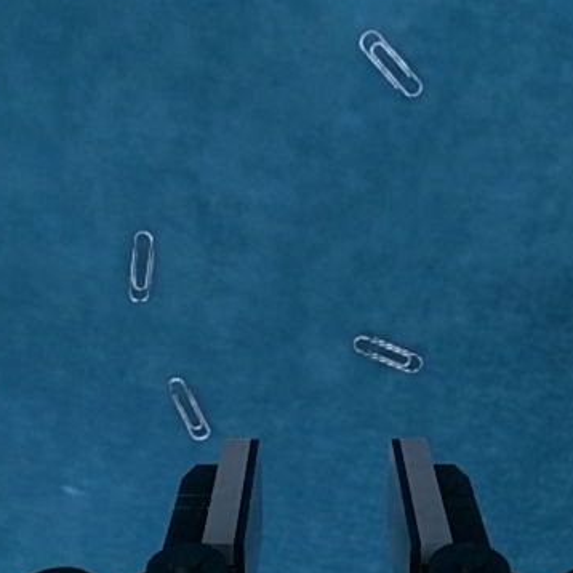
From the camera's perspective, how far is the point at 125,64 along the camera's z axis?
35.7cm

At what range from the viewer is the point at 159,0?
0.35 m

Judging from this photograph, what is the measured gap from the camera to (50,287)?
38.5 cm

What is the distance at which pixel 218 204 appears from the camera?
0.37m

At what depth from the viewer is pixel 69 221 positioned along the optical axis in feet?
1.23

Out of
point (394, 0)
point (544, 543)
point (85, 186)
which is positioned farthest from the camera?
point (544, 543)

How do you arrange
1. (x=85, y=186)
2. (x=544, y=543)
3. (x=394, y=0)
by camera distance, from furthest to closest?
1. (x=544, y=543)
2. (x=85, y=186)
3. (x=394, y=0)

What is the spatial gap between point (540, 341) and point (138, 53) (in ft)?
0.59

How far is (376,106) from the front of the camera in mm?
357

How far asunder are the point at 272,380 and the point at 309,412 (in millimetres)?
20

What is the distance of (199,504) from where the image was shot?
0.570 ft

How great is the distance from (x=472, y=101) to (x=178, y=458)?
0.18 m

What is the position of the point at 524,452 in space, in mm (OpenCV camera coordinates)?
(94, 66, 395)

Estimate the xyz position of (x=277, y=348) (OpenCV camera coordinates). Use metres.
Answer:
(-0.003, 0.024, 0.387)

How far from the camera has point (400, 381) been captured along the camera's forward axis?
1.276ft

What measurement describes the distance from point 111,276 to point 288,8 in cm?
11.7

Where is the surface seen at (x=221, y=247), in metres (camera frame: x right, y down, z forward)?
(-0.024, -0.014, 0.376)

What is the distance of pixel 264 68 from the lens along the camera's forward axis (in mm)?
355

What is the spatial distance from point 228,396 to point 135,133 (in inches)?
4.20

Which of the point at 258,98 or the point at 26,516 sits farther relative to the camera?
the point at 26,516

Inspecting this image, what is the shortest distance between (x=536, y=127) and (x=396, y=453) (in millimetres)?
206

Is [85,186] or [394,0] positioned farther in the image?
[85,186]

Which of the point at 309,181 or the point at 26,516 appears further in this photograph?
the point at 26,516
